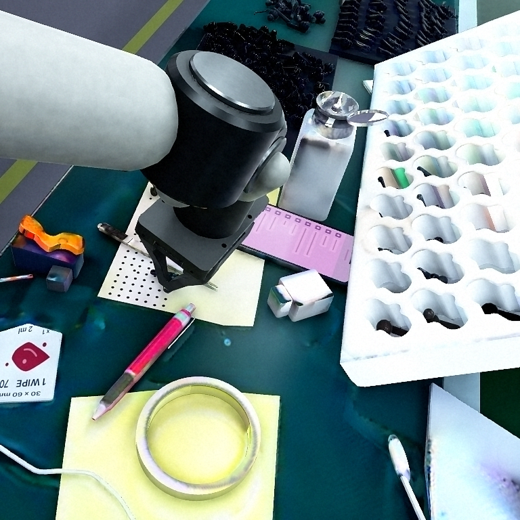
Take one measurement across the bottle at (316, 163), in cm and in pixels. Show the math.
Real span ≈ 13.6 cm
Edges: (288, 210), (356, 101)
Span in pixels = √((356 - 288)² + (210 - 101)²) = 128 px
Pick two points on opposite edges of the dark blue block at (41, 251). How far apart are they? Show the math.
Real span ≈ 6.3 cm
Edges: (13, 239), (80, 269)
Span in pixels = √((80 - 13)² + (269 - 239)²) = 73 px
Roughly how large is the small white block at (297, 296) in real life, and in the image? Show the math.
Real span ≈ 5.9 cm
Edges: (268, 305), (327, 287)
Span in pixels = √((327 - 268)² + (305 - 287)²) = 62 px
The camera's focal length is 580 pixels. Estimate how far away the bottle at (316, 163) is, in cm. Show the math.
Distance = focal length × real span / span in pixels = 580 × 13.6 / 128 = 61.6 cm
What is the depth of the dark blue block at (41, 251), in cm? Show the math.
Distance = focal length × real span / span in pixels = 580 × 6.3 / 73 = 50.1 cm
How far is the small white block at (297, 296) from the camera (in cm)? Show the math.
Distance = focal length × real span / span in pixels = 580 × 5.9 / 62 = 55.2 cm
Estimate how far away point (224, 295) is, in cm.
55.5
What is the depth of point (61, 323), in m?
0.508
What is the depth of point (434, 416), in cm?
49.3
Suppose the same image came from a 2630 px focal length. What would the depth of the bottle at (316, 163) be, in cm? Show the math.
Distance = focal length × real span / span in pixels = 2630 × 13.6 / 128 = 279.4 cm
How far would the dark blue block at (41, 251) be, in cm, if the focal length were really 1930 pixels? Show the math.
Distance = focal length × real span / span in pixels = 1930 × 6.3 / 73 = 166.6 cm
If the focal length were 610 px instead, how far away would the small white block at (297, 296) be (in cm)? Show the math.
Distance = focal length × real span / span in pixels = 610 × 5.9 / 62 = 58.0 cm
